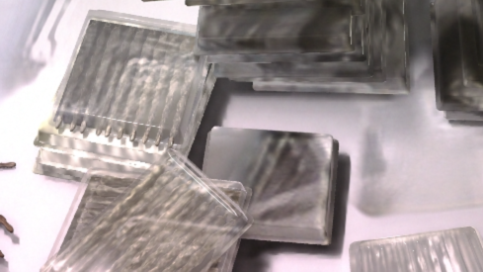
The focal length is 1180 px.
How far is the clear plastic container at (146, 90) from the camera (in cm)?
126.6
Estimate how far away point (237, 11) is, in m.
1.276
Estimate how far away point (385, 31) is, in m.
1.380
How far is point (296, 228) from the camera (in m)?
1.190
